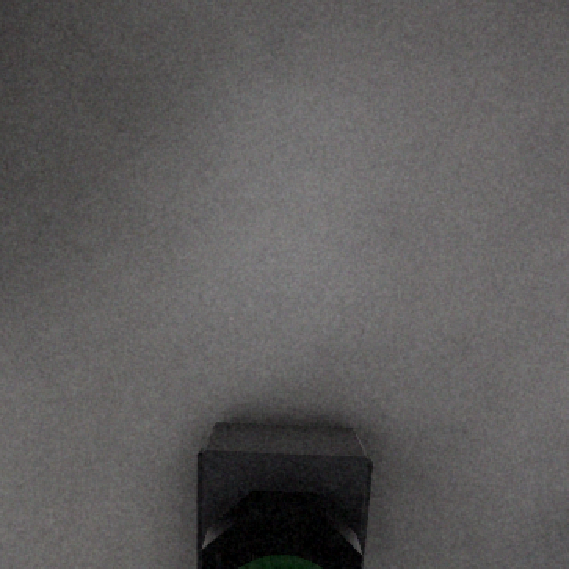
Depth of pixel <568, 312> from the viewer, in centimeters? 20.2 centimeters.
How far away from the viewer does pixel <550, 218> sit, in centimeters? 20.2 centimeters.
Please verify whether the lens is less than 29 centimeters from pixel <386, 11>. Yes.
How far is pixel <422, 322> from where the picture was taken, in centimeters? 20.2 centimeters.
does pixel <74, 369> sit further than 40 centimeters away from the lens No.
